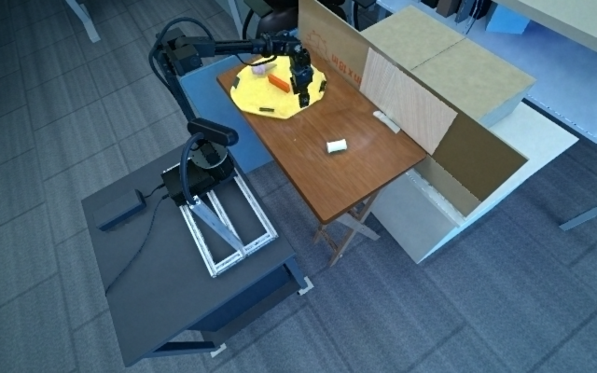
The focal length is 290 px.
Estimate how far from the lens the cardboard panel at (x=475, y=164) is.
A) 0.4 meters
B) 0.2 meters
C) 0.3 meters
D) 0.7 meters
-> D) 0.7 meters
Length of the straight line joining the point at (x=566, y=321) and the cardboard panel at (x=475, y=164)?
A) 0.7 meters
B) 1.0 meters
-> B) 1.0 meters
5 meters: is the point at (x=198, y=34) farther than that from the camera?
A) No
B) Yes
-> A) No
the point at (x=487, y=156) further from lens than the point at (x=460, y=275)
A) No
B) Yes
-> A) No
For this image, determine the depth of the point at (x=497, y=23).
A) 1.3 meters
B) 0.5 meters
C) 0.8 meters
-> A) 1.3 meters
